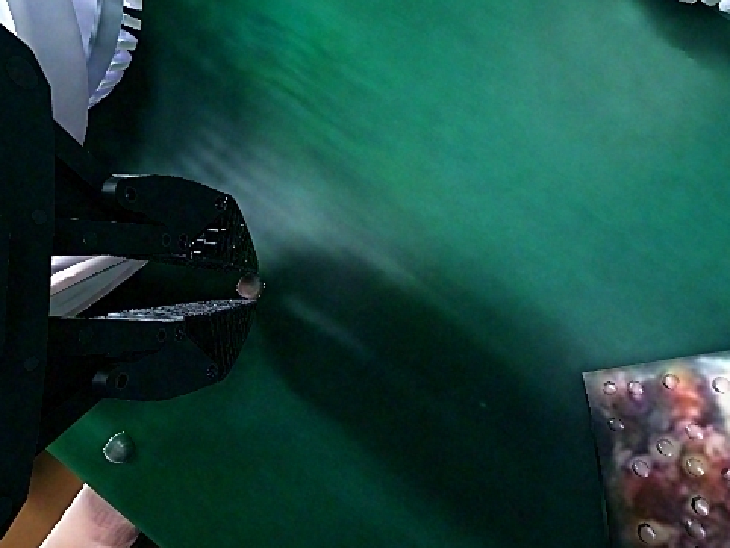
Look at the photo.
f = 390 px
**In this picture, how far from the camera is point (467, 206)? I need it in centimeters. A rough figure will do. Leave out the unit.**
20

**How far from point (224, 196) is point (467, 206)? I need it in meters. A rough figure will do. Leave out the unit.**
0.11

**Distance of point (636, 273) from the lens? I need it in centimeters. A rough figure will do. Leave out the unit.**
18

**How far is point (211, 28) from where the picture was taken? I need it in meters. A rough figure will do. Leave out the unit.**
0.22

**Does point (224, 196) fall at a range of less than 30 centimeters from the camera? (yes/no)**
yes

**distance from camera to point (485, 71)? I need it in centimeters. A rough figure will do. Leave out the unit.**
20

